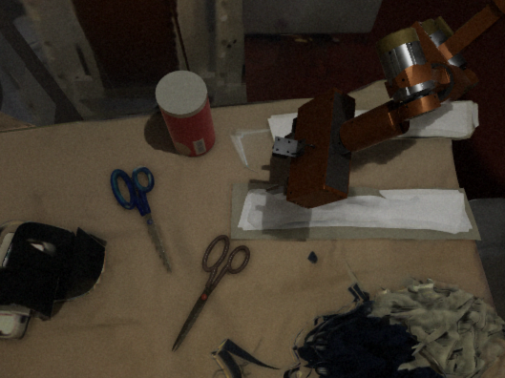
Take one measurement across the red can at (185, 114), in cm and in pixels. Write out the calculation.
Actual size ≈ 8.0 cm
Opposite edges: (165, 122), (209, 105)
Size in pixels = √((209 − 165)² + (122 − 105)²) = 47 px
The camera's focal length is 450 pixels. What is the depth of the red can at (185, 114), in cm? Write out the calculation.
Depth = focal length × actual size / size in pixels = 450 × 8.0 / 47 = 76.6 cm
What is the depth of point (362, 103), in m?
0.915
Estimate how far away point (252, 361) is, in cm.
73.3
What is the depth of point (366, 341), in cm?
69.9
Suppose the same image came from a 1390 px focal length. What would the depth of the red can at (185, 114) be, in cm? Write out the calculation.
Depth = focal length × actual size / size in pixels = 1390 × 8.0 / 47 = 236.6 cm
